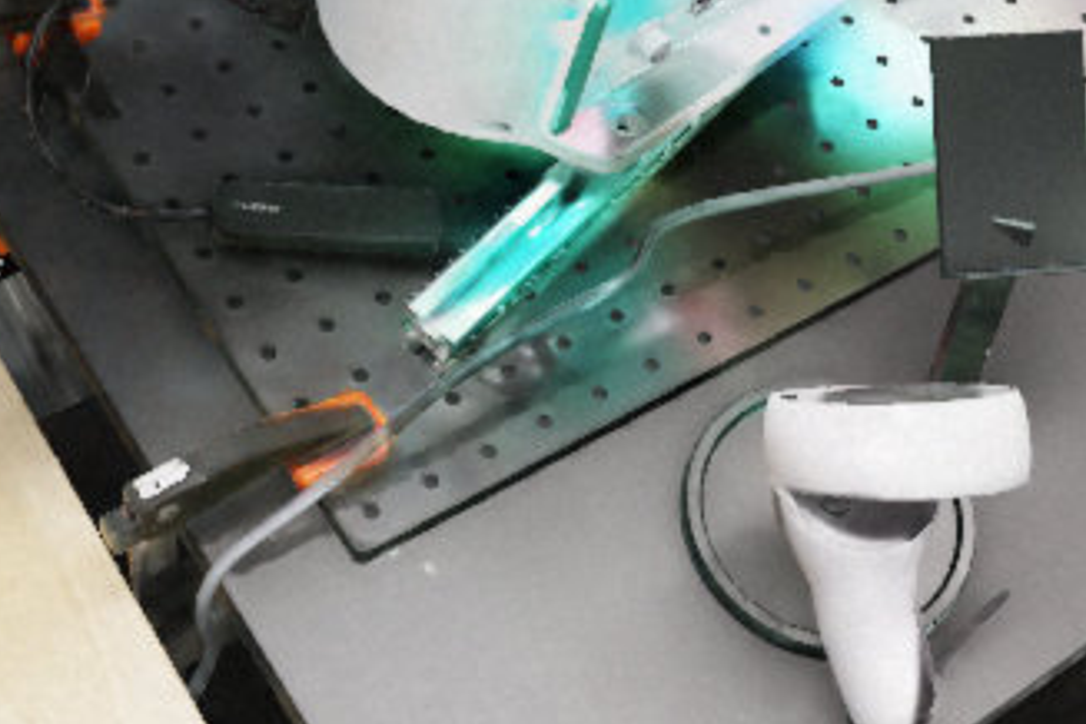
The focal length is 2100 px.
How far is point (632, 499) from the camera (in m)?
0.796
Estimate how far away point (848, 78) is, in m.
0.910
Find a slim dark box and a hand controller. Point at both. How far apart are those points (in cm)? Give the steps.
Slim dark box: at (337, 217), depth ≈ 81.6 cm
Hand controller: at (848, 546), depth ≈ 69.2 cm
Gap across the image ≈ 21.4 cm
Depth gap = 81.6 - 69.2 = 12.4 cm
Straight-line distance = sqrt(gap across the image^2 + depth gap^2) = sqrt(21.4^2 + 12.4^2) = 24.7 cm
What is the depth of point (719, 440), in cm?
80.6
